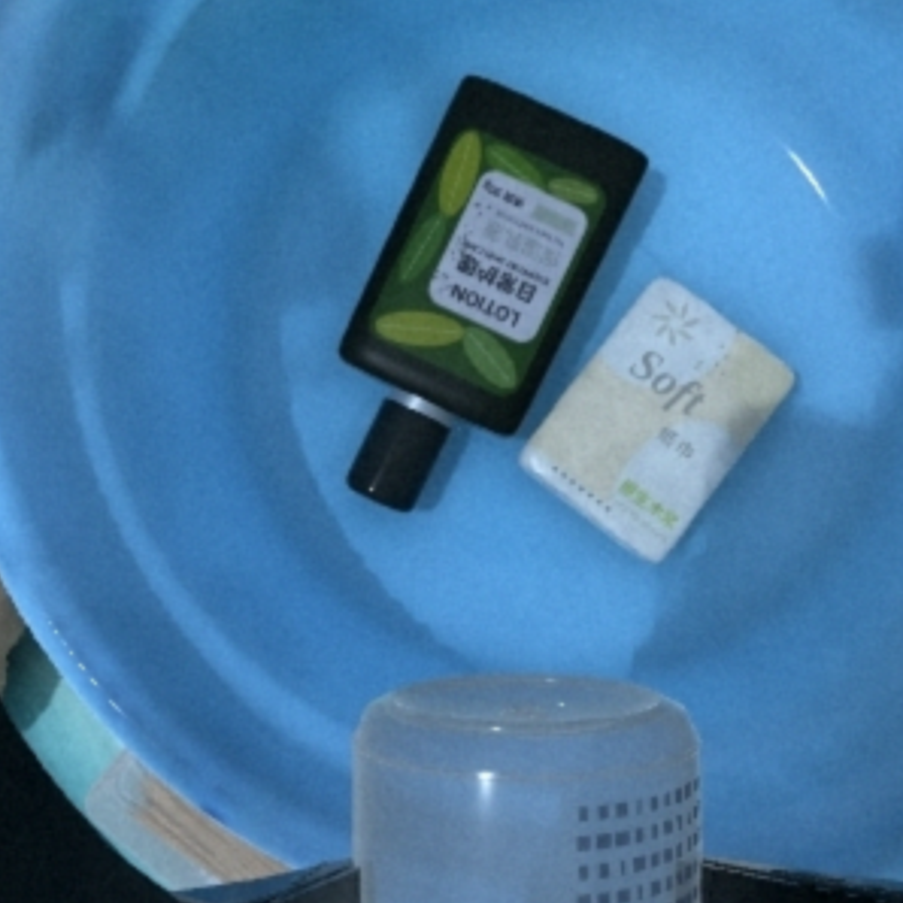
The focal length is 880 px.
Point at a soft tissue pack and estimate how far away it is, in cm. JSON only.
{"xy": [656, 392], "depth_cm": 23.9}
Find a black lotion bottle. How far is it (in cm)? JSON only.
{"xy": [462, 280], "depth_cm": 23.6}
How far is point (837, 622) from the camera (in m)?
0.218
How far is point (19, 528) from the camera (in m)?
0.164
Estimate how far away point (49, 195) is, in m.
0.186
